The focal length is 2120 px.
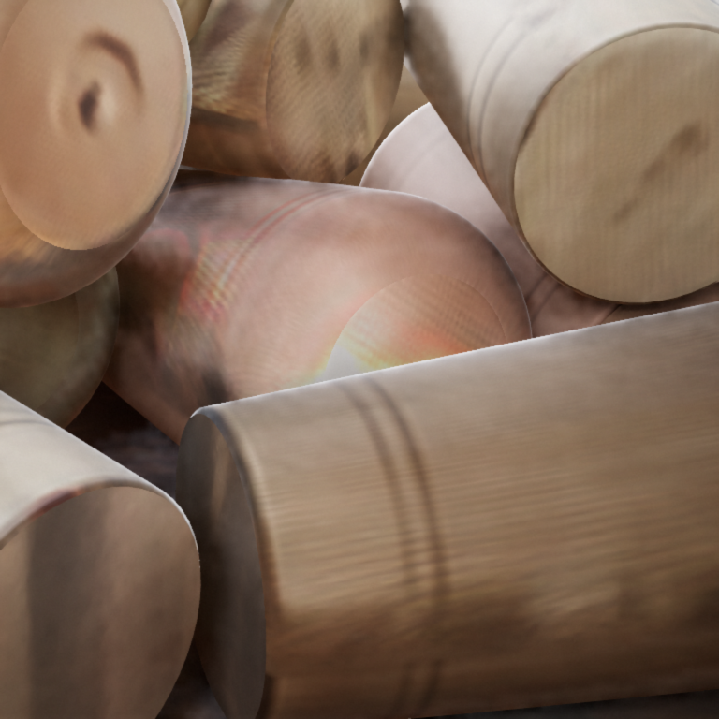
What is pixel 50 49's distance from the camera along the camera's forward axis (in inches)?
12.85

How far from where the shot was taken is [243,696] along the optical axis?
328 millimetres

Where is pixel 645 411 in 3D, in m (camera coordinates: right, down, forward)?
(0.045, 0.008, 0.333)

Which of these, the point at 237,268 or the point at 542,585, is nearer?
the point at 542,585

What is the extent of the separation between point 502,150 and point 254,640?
0.108m

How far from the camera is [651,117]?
37.5 cm

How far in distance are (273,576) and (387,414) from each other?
3.3cm

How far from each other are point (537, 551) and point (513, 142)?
8.5 cm

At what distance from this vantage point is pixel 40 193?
13.00 inches

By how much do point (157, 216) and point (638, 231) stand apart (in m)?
0.102

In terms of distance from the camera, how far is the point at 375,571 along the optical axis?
315mm

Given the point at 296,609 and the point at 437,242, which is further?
the point at 437,242

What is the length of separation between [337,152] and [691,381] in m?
0.125

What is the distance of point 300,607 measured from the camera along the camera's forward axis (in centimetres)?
31.2

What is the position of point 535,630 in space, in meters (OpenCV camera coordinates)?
(0.027, 0.041, 0.324)

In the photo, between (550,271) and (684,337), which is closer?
(684,337)

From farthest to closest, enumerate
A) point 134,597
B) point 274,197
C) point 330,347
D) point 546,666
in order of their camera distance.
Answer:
point 274,197, point 330,347, point 546,666, point 134,597

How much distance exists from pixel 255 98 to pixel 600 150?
0.075 meters

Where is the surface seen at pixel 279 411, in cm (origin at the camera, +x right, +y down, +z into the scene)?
(-1.2, 0.8, 32.8)

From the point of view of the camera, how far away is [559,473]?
1.064 feet

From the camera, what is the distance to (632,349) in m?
0.343

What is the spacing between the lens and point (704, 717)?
0.354m

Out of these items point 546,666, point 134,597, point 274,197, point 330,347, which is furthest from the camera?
point 274,197
